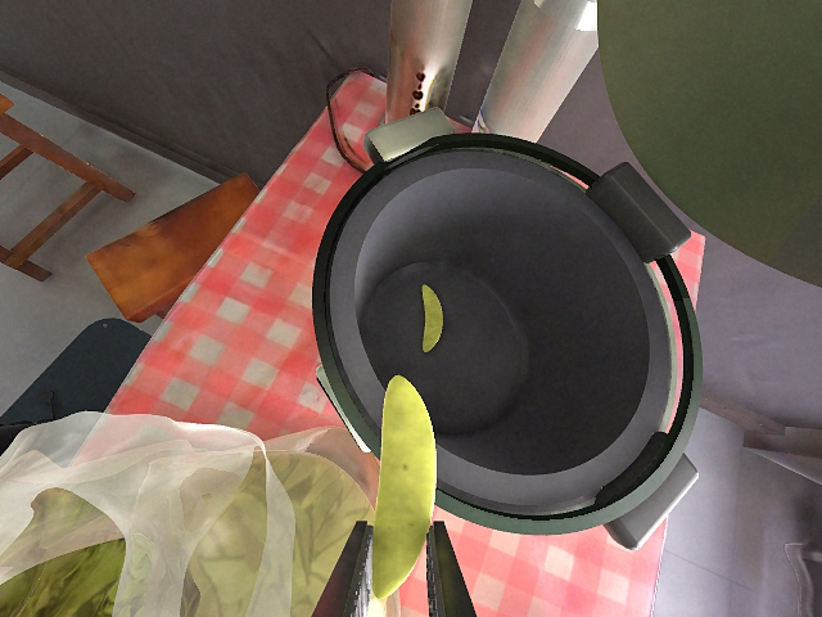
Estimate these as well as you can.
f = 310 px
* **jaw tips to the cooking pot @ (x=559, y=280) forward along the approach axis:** 17 centimetres
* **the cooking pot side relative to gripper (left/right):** Right
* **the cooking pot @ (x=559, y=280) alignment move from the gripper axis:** Right: 16 centimetres / up: 16 centimetres
